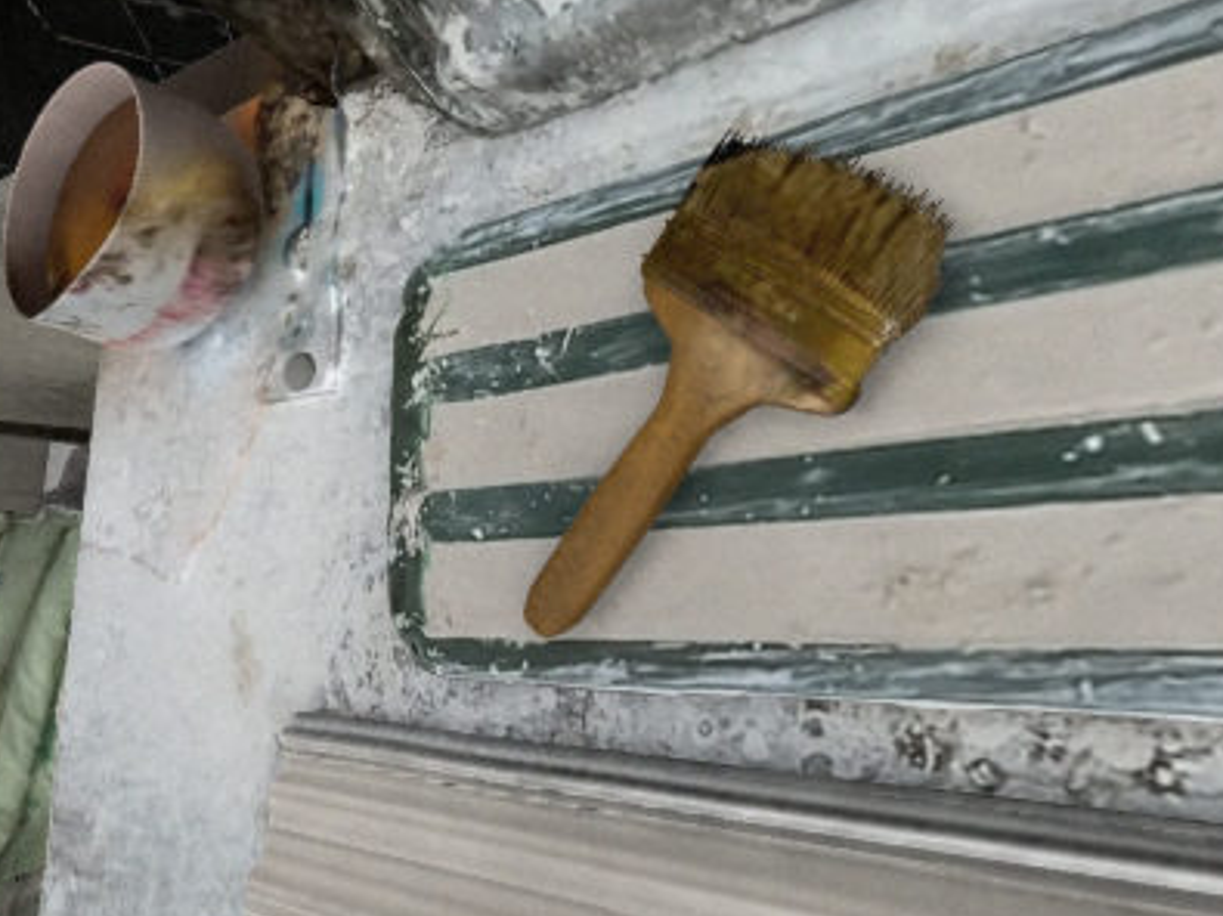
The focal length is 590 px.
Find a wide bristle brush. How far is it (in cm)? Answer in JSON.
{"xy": [794, 252], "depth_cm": 21.0}
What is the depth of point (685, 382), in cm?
22.5
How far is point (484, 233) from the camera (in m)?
0.30
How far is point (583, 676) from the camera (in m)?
0.25
